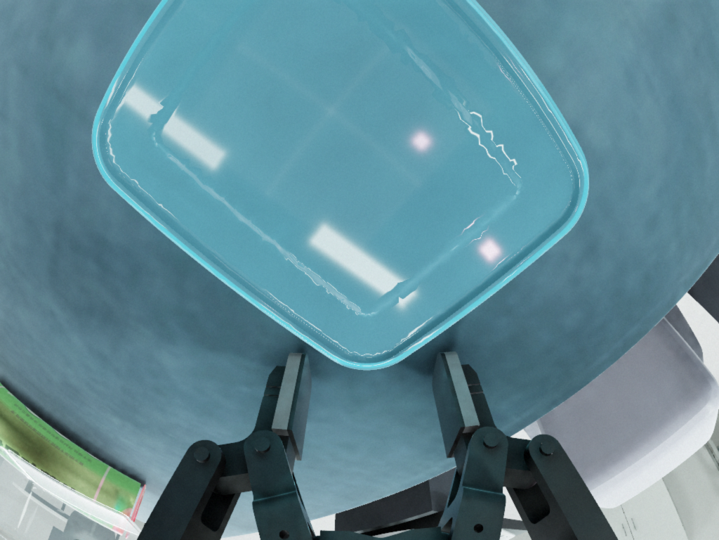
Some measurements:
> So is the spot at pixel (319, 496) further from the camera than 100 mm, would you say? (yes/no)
Yes.
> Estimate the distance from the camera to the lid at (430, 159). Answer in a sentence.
Relative to the camera, the lid at (430, 159) sits at a depth of 83 mm.
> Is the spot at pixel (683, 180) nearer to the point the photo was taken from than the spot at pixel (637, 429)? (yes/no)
Yes.
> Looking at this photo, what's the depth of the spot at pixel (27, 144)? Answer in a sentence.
The z-distance from the camera to the spot at pixel (27, 144) is 79 mm.
